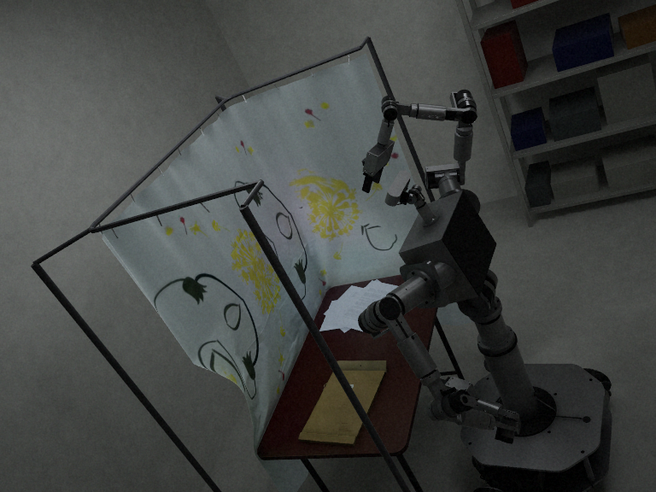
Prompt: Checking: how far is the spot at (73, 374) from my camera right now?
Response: The distance between the lens and the spot at (73, 374) is 2.7 m.

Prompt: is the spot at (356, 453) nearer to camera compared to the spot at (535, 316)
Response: Yes.

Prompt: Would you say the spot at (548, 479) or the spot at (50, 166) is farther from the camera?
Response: When the spot at (548, 479) and the spot at (50, 166) are compared by camera distance, the farther is the spot at (50, 166).

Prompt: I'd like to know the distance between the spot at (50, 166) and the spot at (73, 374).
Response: The segment joining the spot at (50, 166) and the spot at (73, 374) has a length of 1.0 m.

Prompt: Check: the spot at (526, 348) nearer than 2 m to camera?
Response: No.

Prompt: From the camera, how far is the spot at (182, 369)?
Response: In camera coordinates, the spot at (182, 369) has a depth of 3.3 m.

